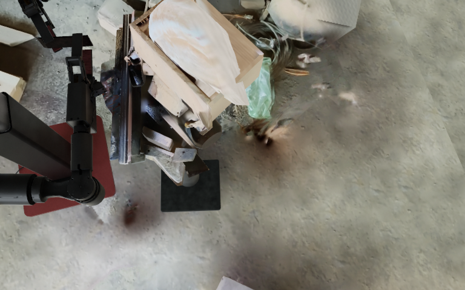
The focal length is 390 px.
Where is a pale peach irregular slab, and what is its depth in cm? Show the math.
Pixel: (183, 22)
Edge pixels: (158, 4), (245, 92)
Size in pixels = √((245 - 158)² + (92 - 4)²) = 124 px
Actual size ≈ 26.8 cm
Depth = focal length · actual size / size in pixels = 390 · 26.8 / 124 = 84.3 cm
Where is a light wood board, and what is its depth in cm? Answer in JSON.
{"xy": [16, 37], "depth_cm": 226.8}
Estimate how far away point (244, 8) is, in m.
2.431
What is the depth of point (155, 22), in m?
0.837
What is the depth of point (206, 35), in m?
0.850
